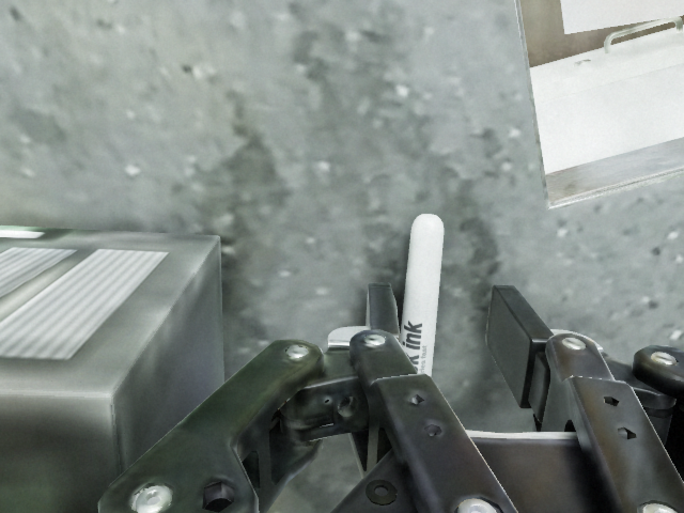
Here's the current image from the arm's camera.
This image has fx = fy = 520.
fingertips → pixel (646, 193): 2.9in
